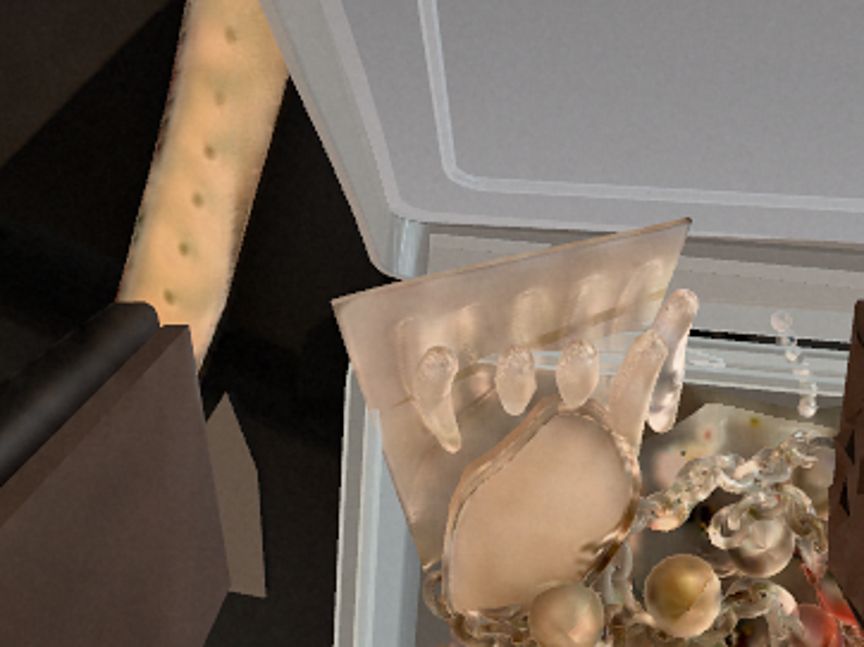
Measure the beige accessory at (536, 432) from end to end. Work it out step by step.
Actual span ≈ 3.7 cm
Edges: (389, 467), (680, 399)
Span in pixels = √((680 − 389)² + (467 − 399)²) = 299 px
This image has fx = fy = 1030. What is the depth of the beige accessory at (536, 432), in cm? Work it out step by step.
Distance from the camera = focal length × actual span ÷ span in pixels = 1030 × 3.7 ÷ 299 = 12.7 cm
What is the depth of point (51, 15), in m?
0.153
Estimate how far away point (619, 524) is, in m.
0.131
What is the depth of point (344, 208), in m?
0.160
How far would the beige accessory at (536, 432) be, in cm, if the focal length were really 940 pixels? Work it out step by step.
Distance from the camera = focal length × actual span ÷ span in pixels = 940 × 3.7 ÷ 299 = 11.6 cm
